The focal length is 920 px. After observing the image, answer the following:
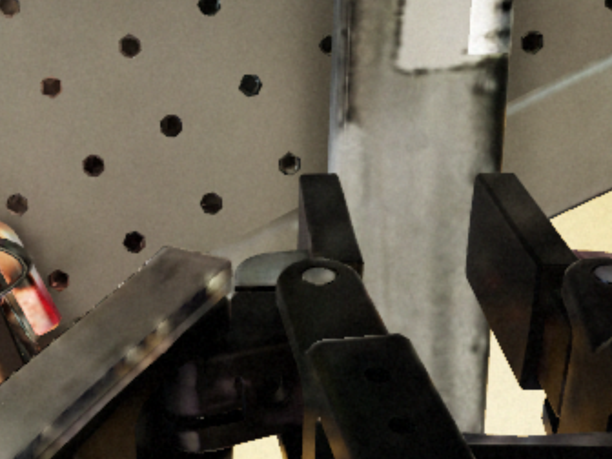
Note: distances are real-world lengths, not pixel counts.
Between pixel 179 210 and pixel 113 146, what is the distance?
0.027m

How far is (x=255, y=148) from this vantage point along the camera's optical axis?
264mm

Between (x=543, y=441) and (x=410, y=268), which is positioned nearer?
(x=543, y=441)

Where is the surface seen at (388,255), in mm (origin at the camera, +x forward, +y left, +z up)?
(243, -21, -7)

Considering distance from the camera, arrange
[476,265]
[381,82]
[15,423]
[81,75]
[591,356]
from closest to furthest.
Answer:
[15,423] → [591,356] → [476,265] → [381,82] → [81,75]

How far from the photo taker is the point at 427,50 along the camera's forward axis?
0.234 m

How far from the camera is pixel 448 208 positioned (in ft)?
0.794

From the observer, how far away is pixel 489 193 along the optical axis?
0.162 metres

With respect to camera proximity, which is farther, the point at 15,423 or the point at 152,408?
the point at 152,408

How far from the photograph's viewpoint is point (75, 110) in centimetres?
25.7

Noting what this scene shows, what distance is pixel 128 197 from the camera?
0.263 metres

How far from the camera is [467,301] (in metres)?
0.247

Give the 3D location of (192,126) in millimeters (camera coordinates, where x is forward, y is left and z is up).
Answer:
(261, 33, 30)

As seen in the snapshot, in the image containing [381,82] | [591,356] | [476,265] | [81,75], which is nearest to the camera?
[591,356]

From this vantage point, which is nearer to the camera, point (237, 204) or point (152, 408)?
point (152, 408)

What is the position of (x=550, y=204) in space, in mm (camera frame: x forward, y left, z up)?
(287, -74, 8)

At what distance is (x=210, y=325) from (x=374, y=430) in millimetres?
33

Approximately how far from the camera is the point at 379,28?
0.760 feet

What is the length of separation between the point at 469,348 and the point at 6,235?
0.429 feet

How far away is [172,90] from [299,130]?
0.126 feet

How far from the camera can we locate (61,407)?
9.4 centimetres

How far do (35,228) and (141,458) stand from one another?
0.153 metres

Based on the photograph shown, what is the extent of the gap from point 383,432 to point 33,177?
0.193 metres
